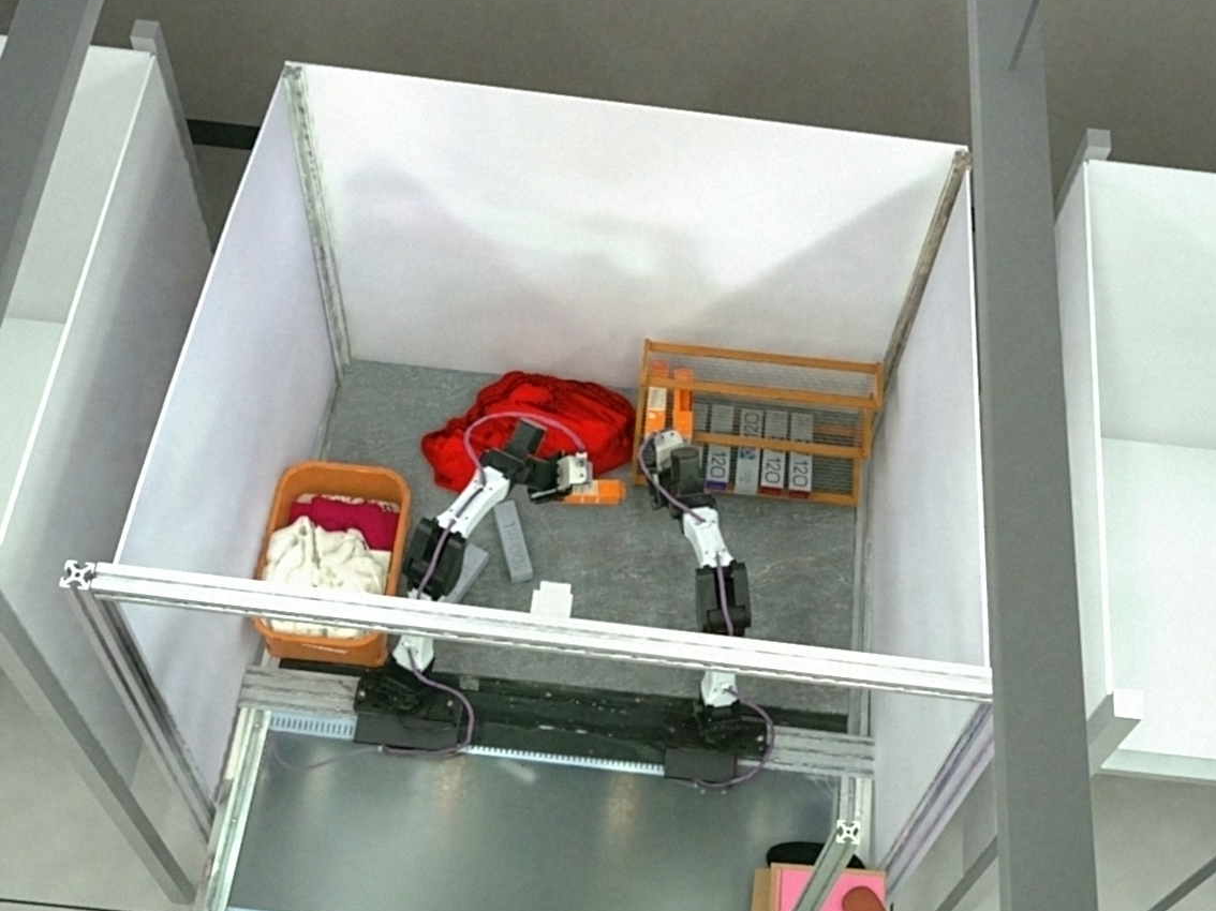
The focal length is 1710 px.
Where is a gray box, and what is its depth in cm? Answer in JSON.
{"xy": [515, 543], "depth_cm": 350.8}
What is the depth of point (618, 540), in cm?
357.0
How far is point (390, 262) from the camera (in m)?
3.437
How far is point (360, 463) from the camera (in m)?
3.615
